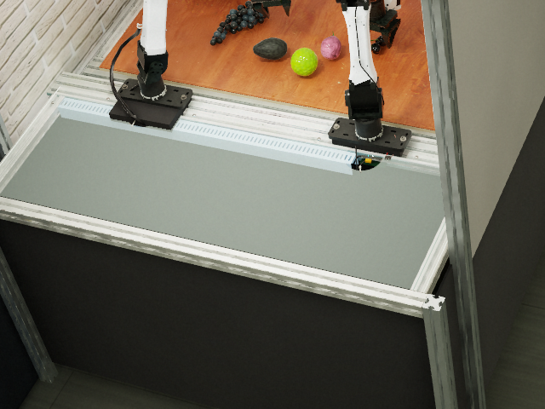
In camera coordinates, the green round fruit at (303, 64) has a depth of 359 centimeters.
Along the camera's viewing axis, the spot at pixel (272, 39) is 367 centimeters out.
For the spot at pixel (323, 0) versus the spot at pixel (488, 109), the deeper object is the spot at pixel (323, 0).
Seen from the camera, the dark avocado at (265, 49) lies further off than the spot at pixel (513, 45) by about 48 centimeters.
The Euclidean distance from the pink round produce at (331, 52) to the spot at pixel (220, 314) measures 74 centimeters.
